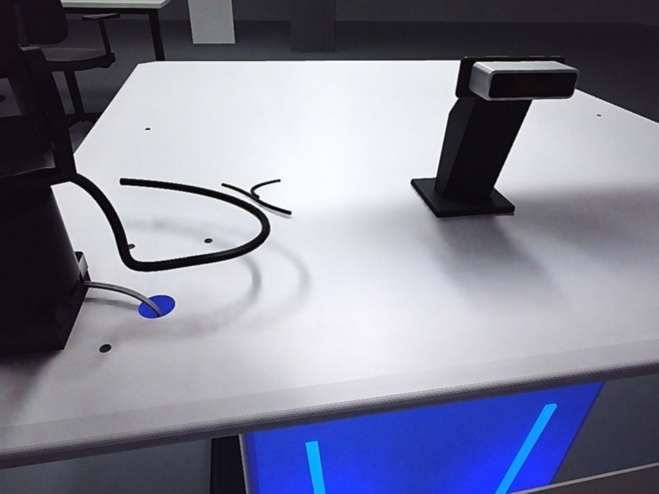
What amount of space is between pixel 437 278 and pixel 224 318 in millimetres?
131

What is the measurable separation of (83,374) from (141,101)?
44.5 cm

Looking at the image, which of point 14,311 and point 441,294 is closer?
point 14,311

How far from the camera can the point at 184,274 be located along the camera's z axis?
273 millimetres

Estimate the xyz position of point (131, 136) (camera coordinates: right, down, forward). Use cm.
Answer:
(-20.4, -11.4, 46.1)

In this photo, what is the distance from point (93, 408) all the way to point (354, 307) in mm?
136

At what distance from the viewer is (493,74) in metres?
0.259

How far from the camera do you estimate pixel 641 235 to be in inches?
13.01

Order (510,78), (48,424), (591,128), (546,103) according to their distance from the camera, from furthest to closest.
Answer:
1. (546,103)
2. (591,128)
3. (510,78)
4. (48,424)

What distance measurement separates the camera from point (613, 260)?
302 millimetres

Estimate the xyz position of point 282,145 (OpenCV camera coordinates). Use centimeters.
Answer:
(-4.8, -10.4, 45.6)

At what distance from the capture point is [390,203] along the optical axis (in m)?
0.358

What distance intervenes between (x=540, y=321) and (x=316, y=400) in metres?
0.135

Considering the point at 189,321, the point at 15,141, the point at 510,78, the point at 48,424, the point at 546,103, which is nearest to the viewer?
the point at 15,141

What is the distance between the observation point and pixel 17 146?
0.162 meters

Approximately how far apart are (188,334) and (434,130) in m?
0.380

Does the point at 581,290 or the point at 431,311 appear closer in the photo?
the point at 431,311

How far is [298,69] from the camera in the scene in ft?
2.430

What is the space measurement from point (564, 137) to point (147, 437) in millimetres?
509

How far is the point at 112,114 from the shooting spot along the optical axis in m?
0.516

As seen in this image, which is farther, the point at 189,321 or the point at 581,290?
the point at 581,290

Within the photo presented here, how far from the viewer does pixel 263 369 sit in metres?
0.214

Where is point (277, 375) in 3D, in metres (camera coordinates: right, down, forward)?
(-0.025, 0.061, 0.211)
